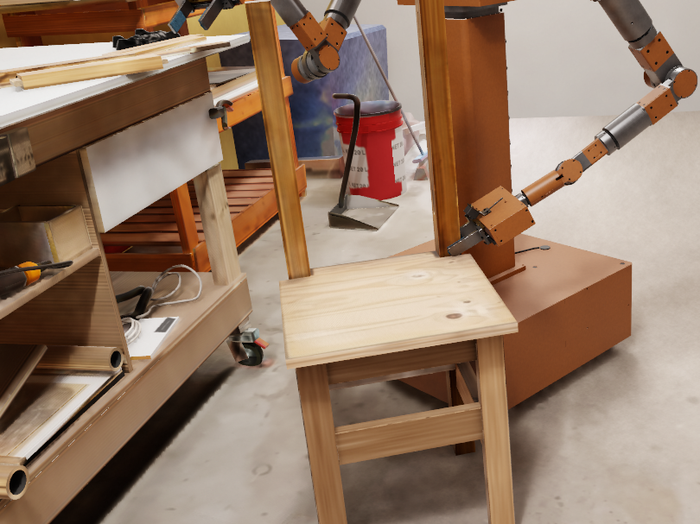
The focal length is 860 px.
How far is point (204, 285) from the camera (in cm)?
226.5
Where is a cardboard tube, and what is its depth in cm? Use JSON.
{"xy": [102, 360], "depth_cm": 175.6}
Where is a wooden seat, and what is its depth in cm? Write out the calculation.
Location: (415, 334)
Endpoints: (301, 409), (507, 392)
Size in pixels = sqrt((507 - 301)^2 + (409 - 392)^2) = 207 px
True size ≈ 35.7 cm
Depth = focal length * true size / size in pixels = 860 * 35.7 / 207 = 148.3 cm
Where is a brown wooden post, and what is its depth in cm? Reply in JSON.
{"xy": [435, 112], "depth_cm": 161.7}
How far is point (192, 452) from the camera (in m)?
2.00
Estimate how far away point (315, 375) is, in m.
1.43
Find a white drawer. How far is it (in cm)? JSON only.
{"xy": [154, 142], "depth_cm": 187.6}
